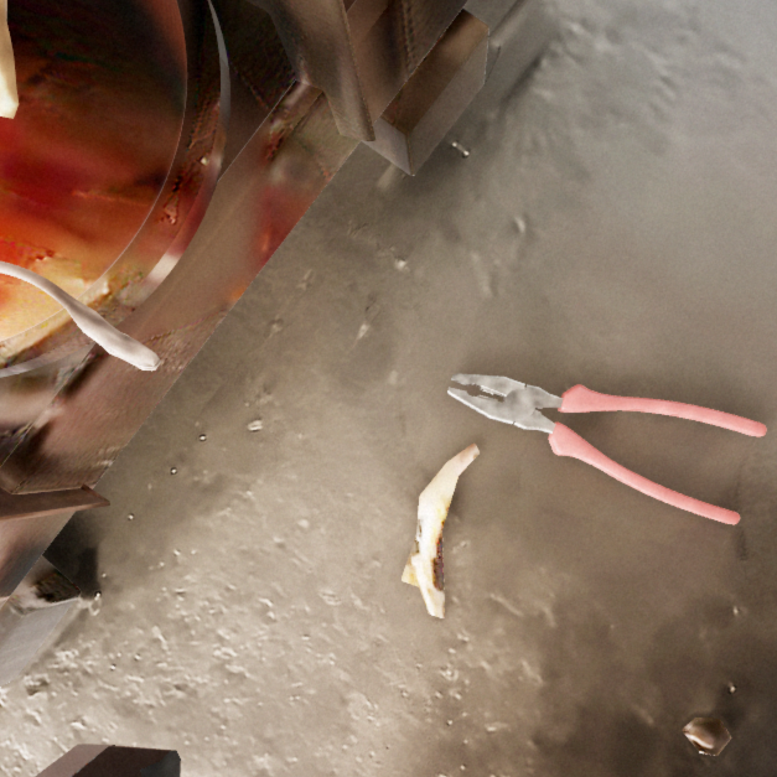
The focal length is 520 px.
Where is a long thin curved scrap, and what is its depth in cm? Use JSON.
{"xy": [425, 565], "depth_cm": 36.4}
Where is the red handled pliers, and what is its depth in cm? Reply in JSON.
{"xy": [518, 414], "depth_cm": 36.1}
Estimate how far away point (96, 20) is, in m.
0.159
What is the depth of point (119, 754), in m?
0.075
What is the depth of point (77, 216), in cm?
18.2
